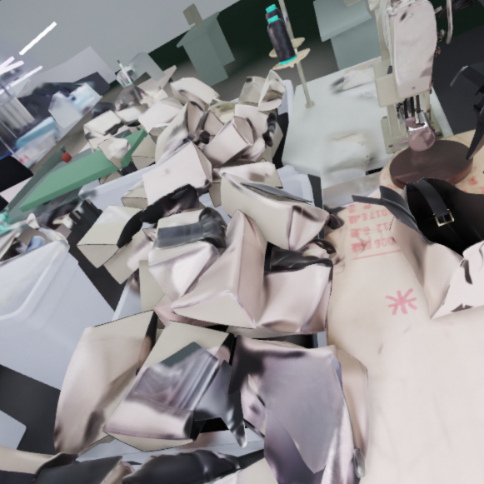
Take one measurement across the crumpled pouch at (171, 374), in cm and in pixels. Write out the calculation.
True size ≈ 25.3 cm
Edge pixels: (169, 320), (174, 447)
Apparent size = √((174 - 169)² + (447 - 320)²) = 127 px
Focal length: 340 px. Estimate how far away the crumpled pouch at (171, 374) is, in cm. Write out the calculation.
Distance = focal length × true size / apparent size = 340 × 25.3 / 127 = 67.7 cm
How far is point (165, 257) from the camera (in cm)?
74.0
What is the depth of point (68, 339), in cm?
173.9
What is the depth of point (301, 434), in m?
0.50
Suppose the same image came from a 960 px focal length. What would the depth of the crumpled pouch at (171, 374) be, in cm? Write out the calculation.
Distance = focal length × true size / apparent size = 960 × 25.3 / 127 = 191.2 cm
